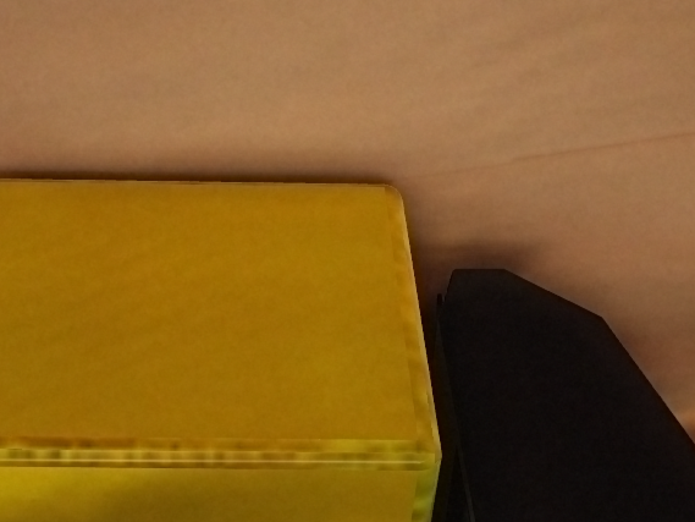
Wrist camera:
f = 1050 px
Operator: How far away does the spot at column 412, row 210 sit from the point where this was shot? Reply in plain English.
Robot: Along the camera's viewing axis, the spot at column 412, row 210 is 3.1 inches out.
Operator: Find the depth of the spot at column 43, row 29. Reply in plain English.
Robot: As far as I can tell, the spot at column 43, row 29 is 2.6 inches from the camera.
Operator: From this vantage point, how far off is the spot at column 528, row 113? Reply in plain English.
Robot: The spot at column 528, row 113 is at a depth of 2.9 inches.
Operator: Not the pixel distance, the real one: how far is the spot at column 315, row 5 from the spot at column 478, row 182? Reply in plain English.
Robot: The spot at column 315, row 5 and the spot at column 478, row 182 sit about 0.7 inches from each other.
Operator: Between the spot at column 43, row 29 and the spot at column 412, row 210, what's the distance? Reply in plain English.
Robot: The direct distance between the spot at column 43, row 29 and the spot at column 412, row 210 works out to 1.1 inches.
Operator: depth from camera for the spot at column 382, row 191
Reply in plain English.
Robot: The picture puts the spot at column 382, row 191 at a depth of 2.9 inches.
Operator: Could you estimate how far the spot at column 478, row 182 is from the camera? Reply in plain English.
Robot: The camera's distance to the spot at column 478, row 182 comes out to 3.0 inches.
